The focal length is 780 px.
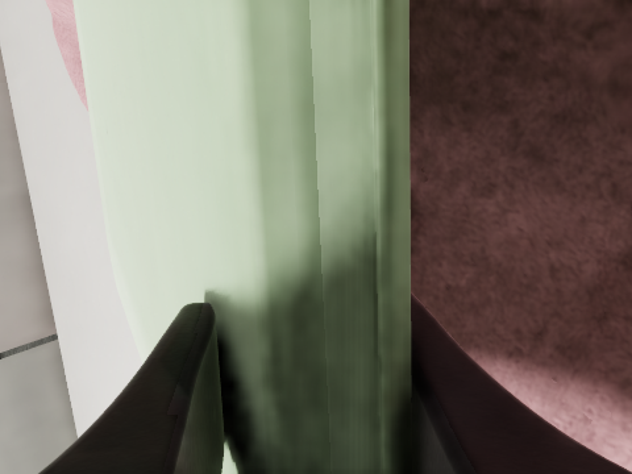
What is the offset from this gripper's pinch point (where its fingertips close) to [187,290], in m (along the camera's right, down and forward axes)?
(-0.019, -0.007, 0.012)

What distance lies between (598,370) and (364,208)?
4.16 inches

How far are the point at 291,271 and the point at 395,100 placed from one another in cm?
2.2

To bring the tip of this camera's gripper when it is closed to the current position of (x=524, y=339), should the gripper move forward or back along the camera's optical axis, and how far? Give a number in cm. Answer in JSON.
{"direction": "forward", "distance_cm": 6.0}

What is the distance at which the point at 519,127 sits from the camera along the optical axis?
6.53 inches

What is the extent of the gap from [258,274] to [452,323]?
121mm

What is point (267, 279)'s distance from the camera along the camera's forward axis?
0.286 feet

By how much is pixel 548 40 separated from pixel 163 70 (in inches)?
3.06

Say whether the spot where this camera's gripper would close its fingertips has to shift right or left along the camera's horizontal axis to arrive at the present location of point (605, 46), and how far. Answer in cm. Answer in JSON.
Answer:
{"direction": "right", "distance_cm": 5.7}

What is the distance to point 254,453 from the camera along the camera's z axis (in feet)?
0.339

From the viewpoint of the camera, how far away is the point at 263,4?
0.253 ft

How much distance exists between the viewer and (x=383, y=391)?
87 millimetres

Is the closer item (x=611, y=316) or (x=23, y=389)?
(x=611, y=316)

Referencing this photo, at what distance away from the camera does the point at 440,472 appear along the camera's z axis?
0.079 m

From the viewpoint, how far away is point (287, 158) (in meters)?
0.082

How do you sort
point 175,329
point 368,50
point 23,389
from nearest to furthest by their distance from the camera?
point 368,50 → point 175,329 → point 23,389

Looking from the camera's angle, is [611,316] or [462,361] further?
[611,316]

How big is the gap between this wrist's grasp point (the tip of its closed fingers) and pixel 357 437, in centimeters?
3.3

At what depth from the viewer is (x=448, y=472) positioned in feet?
0.247

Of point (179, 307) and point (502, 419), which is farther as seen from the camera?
point (179, 307)

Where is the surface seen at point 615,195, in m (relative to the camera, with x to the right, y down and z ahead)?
(0.057, -0.008, 0.152)

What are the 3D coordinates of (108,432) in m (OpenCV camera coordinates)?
(-0.022, 0.021, 0.083)

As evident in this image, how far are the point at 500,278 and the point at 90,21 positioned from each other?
0.146m

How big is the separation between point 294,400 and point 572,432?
0.346ft

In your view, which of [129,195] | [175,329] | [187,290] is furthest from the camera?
[129,195]

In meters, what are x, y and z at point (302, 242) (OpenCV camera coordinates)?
(-0.002, 0.001, 0.085)

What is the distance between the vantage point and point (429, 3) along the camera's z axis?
17.6 cm
